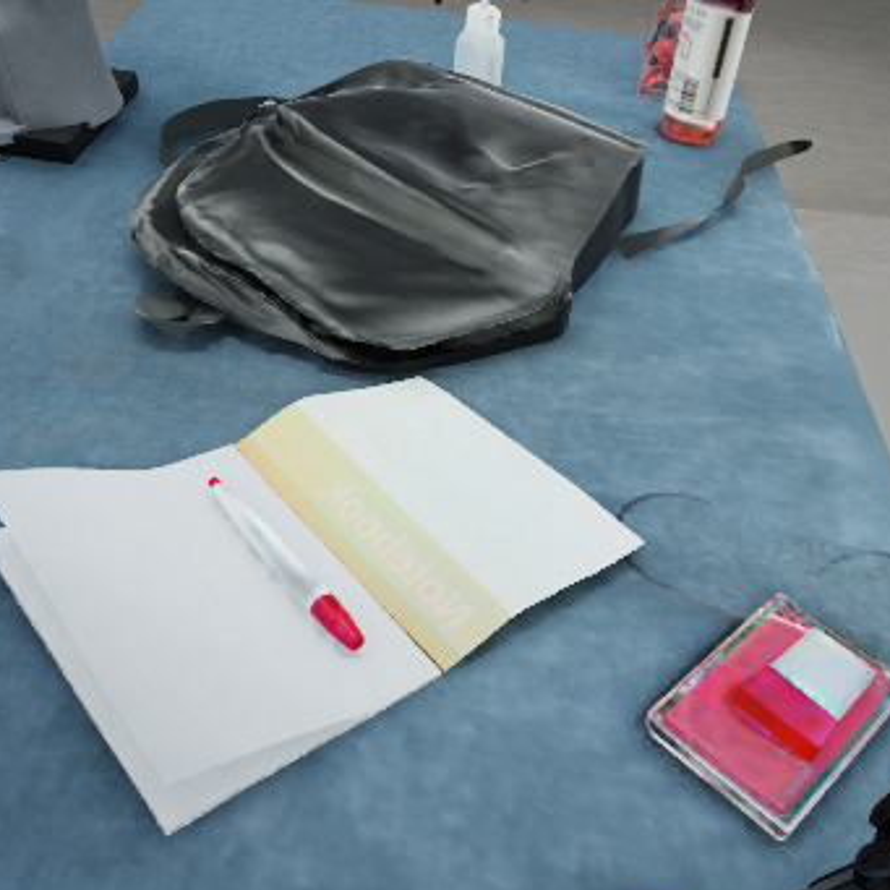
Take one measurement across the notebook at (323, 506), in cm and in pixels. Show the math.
Physical span ≈ 29.2 cm
Edge pixels: (57, 664), (479, 415)
Apparent span = sqrt((479 - 57)^2 + (664 - 415)^2) = 490 px
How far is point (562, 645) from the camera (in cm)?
49.8
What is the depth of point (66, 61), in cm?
78.9
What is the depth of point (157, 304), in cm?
65.7
